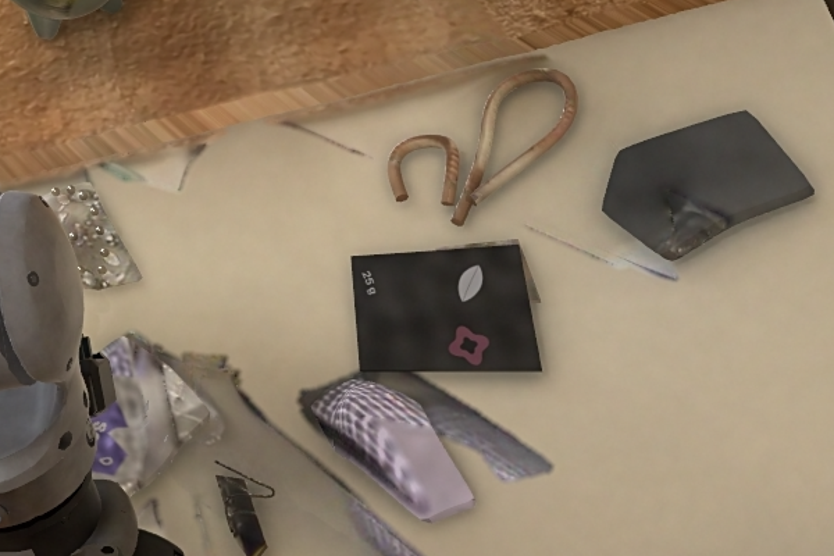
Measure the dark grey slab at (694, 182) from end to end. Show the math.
Real size: about 10.8 cm
Edge pixels: (614, 221), (778, 143)
Size in pixels = sqrt((778 - 614)^2 + (221 - 143)^2) = 182 px
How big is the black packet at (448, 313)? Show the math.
Real size: about 9.8 cm
Edge pixels: (355, 320), (530, 308)
Size in pixels = sqrt((530 - 355)^2 + (320 - 308)^2) = 175 px
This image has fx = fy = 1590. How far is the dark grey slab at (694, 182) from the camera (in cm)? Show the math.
Distance = focal length * real size / size in pixels = 1590 * 10.8 / 182 = 94.4 cm
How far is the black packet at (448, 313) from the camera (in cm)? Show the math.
Distance = focal length * real size / size in pixels = 1590 * 9.8 / 175 = 89.0 cm
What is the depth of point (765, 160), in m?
0.914
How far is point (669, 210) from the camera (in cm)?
90.0
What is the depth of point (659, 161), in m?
0.914
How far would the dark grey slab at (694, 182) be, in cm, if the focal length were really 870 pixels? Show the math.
Distance = focal length * real size / size in pixels = 870 * 10.8 / 182 = 51.6 cm
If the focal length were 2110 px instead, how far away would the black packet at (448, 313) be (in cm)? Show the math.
Distance = focal length * real size / size in pixels = 2110 * 9.8 / 175 = 118.2 cm
